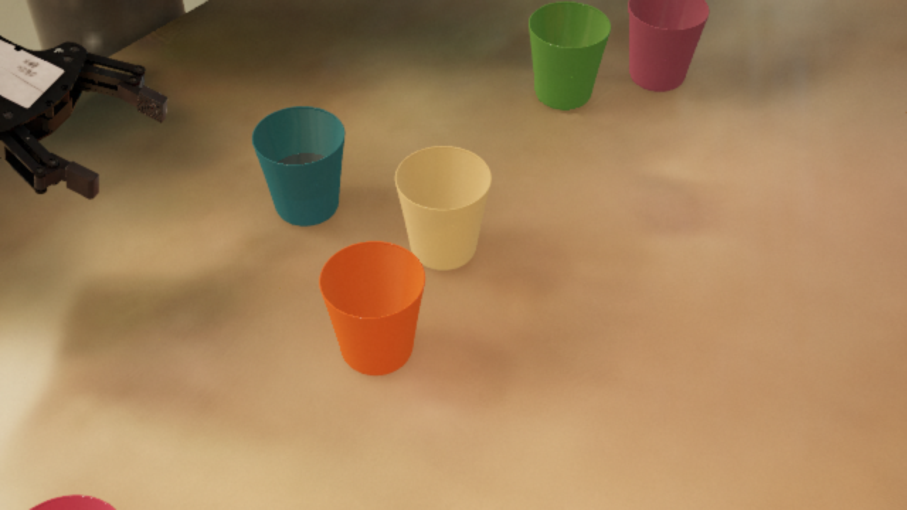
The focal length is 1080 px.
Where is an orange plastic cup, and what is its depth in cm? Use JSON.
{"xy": [363, 320], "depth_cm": 77.9}
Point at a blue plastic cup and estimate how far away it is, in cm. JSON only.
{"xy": [301, 143], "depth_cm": 97.0}
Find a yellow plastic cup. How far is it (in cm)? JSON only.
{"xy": [431, 206], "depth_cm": 94.7}
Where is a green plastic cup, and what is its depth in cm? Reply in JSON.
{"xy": [573, 68], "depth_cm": 103.2}
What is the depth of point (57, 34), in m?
1.180
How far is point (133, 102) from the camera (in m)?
0.706
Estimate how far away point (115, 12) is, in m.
1.159
